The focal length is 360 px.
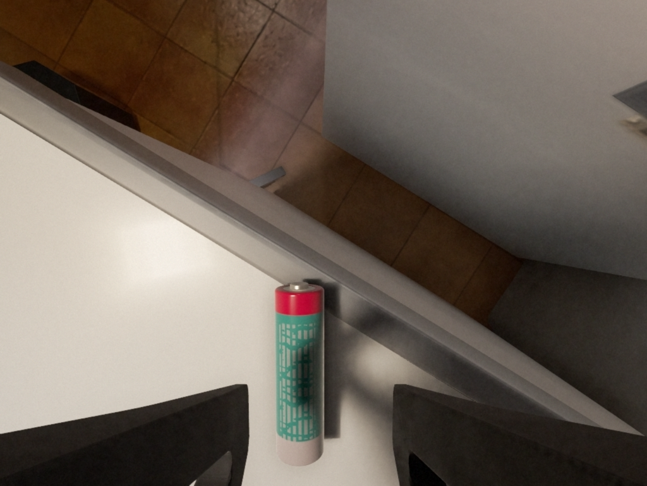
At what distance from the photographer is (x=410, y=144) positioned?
59.6 cm

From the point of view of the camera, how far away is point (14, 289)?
111 millimetres

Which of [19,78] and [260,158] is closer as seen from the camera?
[19,78]

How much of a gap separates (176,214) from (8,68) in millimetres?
97

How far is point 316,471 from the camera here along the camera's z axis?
0.116 meters

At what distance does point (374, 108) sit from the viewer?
539 millimetres

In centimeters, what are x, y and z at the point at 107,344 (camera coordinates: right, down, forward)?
(-6.7, 3.1, 11.2)

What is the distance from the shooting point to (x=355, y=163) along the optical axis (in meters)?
0.938

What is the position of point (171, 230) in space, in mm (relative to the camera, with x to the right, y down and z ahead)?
(-46, -4, 110)

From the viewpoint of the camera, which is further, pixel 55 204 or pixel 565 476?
pixel 55 204

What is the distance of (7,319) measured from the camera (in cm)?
11.2

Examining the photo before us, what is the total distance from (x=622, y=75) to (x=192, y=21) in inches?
37.72

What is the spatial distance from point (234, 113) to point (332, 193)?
1.061ft

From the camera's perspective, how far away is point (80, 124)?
0.109 meters

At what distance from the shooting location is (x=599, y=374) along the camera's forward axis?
59.3cm

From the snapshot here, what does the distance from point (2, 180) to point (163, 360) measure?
0.072 m
